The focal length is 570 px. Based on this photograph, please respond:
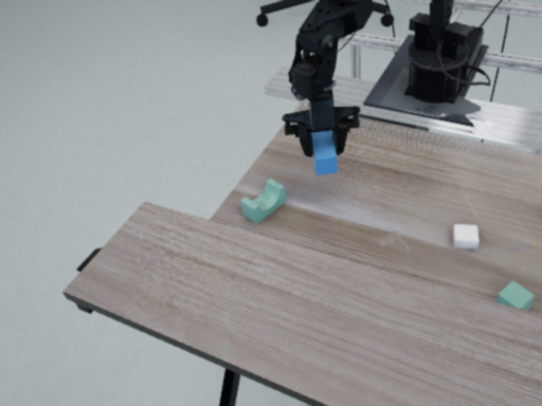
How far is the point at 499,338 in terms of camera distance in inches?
19.99

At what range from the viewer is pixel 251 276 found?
0.589 metres

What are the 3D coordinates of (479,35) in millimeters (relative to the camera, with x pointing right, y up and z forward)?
(374, 301, 1032)

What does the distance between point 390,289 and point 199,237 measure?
0.706 feet

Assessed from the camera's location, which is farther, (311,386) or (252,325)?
(252,325)

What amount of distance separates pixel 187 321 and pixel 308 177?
0.388 meters

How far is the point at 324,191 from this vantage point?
2.815ft

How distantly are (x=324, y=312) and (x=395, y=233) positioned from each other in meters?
0.272

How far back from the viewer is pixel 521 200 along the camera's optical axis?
2.628 feet

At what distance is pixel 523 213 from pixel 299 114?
0.335m

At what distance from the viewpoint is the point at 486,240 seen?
0.757 metres

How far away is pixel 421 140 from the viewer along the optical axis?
0.918 m

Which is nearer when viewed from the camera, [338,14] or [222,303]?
[222,303]

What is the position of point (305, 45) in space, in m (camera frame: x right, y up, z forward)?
(0.041, 0.189, 0.692)

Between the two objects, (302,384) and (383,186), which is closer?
(302,384)

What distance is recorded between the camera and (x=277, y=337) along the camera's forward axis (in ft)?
1.752

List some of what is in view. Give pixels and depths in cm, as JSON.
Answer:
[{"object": "green arch block", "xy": [271, 197], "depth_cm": 84.0}, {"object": "small white block", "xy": [470, 239], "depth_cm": 74.1}]

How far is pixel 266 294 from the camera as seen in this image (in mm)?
571
